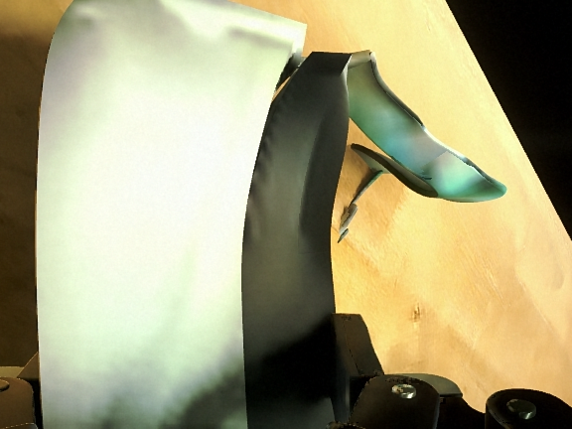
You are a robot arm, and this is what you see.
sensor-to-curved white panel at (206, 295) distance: 12.3 cm
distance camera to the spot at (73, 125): 10.3 cm
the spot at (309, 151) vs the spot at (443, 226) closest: the spot at (309, 151)
